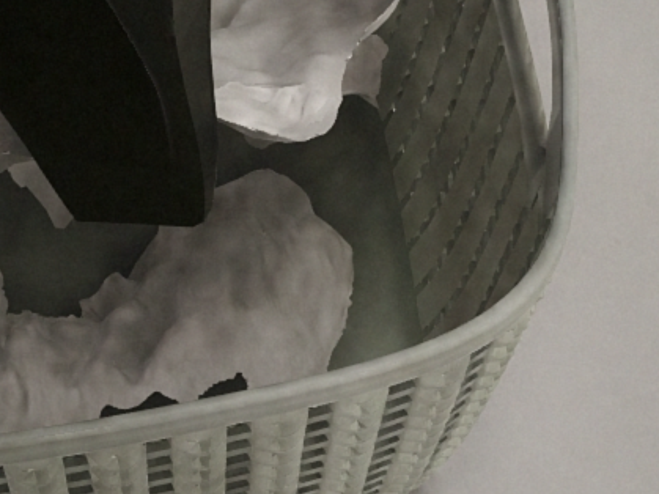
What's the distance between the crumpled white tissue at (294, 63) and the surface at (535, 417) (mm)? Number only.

117

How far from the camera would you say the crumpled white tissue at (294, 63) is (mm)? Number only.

265

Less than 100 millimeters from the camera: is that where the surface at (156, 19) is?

no

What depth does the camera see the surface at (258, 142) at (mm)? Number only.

372

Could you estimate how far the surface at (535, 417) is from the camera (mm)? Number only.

357

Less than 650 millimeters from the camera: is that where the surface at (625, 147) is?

yes

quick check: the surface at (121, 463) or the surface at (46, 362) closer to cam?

surface at (121, 463)

